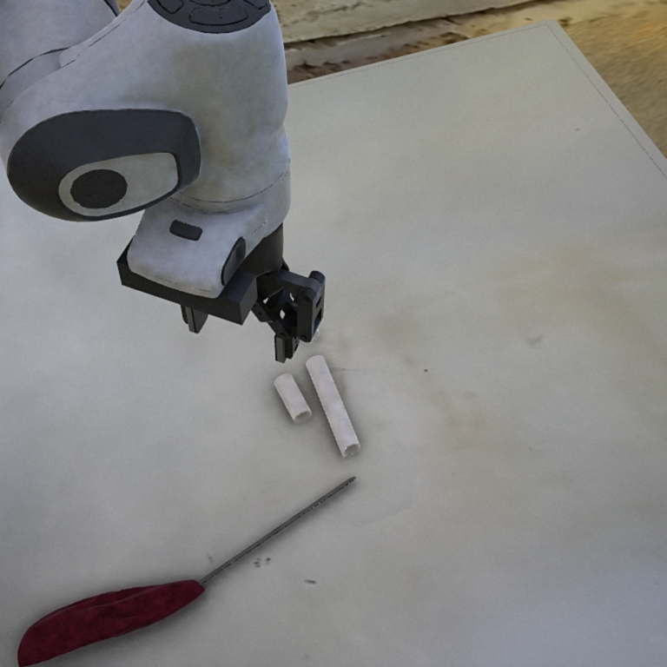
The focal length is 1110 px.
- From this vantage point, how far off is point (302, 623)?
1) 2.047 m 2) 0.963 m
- 2
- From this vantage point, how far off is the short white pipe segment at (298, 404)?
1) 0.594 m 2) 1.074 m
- 2
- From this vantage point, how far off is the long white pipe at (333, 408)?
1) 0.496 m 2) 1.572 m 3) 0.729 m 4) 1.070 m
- 4
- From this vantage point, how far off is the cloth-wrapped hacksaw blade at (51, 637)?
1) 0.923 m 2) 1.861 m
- 1
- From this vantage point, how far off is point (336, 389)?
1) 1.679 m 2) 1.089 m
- 2
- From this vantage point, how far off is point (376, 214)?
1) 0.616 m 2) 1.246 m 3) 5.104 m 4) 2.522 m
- 2
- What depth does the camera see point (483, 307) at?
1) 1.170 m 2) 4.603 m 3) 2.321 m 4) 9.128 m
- 1
